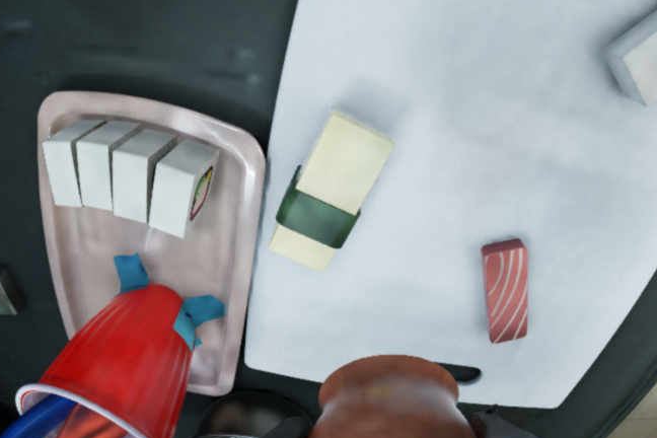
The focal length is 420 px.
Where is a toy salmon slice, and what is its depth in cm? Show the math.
Location: (512, 320)
Edge pixels: (484, 292), (528, 289)
Apparent size = √((528 − 484)² + (292 − 289)²) = 44 px
Physical size ≈ 2.8 cm
Depth = focal length × physical size ÷ apparent size = 420 × 2.8 ÷ 44 = 26.7 cm
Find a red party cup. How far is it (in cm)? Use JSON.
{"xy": [141, 390], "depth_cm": 18.6}
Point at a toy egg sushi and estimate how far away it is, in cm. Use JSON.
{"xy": [339, 193], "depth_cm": 18.9}
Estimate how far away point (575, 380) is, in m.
0.32
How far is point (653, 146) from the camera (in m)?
0.21
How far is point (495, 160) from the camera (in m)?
0.22
